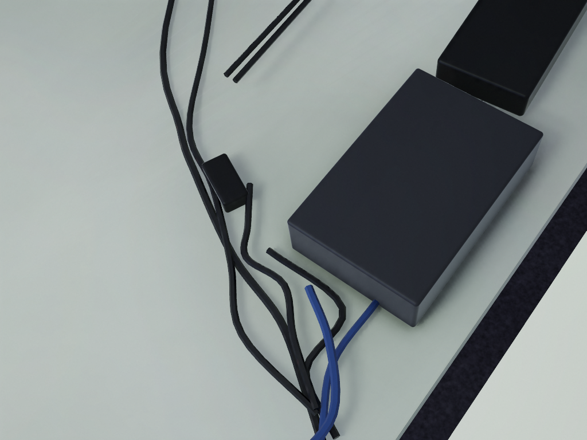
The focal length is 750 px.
Input: Quick one: the dark grey box at [445, 147] nearer the lens than the surface at [260, 67]?
Output: yes
Input: Find the depth of the surface at [374, 389]. (in cm)
Output: 58.0
Input: Could you check which is nearer to the camera, the surface at [206, 134] or the surface at [377, 314]?
Output: surface at [377, 314]
Input: Between the surface at [55, 262] and the surface at [112, 6], which is at greater depth?
Output: surface at [112, 6]
